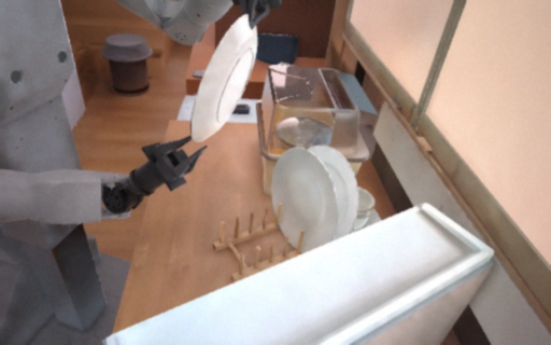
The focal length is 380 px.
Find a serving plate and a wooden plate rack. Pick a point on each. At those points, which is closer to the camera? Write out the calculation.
Serving plate: pixel (234, 54), depth ~ 62.7 cm
Wooden plate rack: pixel (231, 239), depth ~ 93.3 cm
Comparison: 62.7 < 93.3
Closer to the camera: serving plate
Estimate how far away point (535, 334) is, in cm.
53.8
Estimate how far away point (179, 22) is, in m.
1.032
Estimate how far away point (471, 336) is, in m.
0.748
